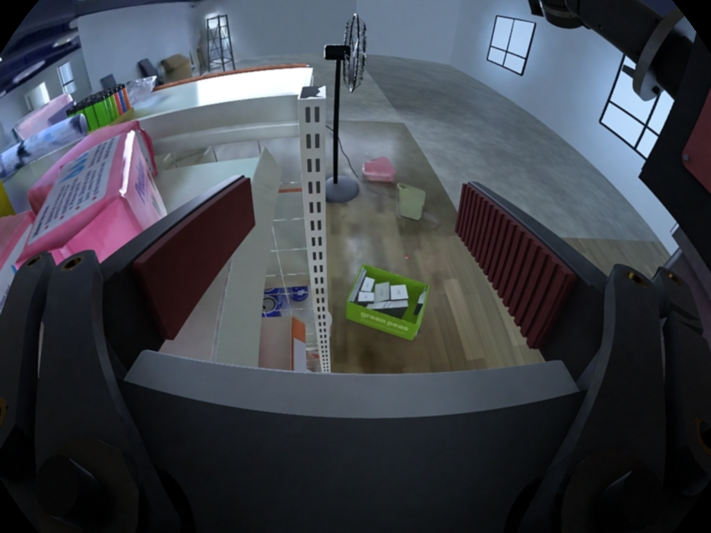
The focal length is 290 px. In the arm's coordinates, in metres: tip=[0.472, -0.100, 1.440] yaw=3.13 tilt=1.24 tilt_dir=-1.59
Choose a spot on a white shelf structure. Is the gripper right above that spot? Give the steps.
White shelf structure: pixel (315, 153)
Going straight down, the gripper lands at: (337, 446)
Gap right in the picture ≈ -0.046 m
Gap up in the picture ≈ 0.201 m
Picture right, in the arm's axes = (cos(yaw), sin(yaw)) = (cos(3.13), sin(3.13)) = (-1.000, 0.012)
Picture up, in the arm's axes = (-sin(yaw), cos(yaw)) = (-0.012, -1.000)
Move = gap right × picture right + gap up × picture up = -0.046 × (-1.000, 0.012) + 0.201 × (-0.012, -1.000) = (0.044, -0.202) m
Goal = tip + move = (0.472, -0.100) + (0.044, -0.202) = (0.516, -0.302) m
Distance to move = √(0.044² + (-0.202)²) = 0.207 m
Lined up (within 0.02 m)? 0.207 ≥ 0.02, so no
